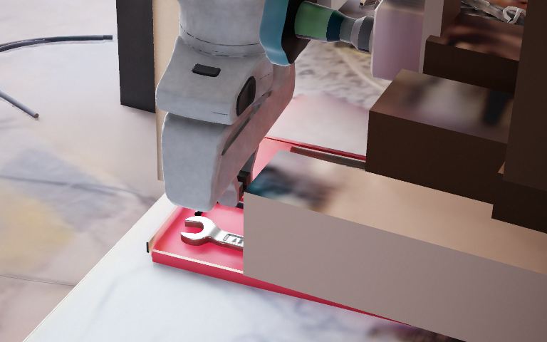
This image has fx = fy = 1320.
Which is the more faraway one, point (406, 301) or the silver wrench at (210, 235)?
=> silver wrench at (210, 235)
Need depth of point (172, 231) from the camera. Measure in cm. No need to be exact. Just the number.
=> 113
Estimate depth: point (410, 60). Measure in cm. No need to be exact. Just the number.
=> 76
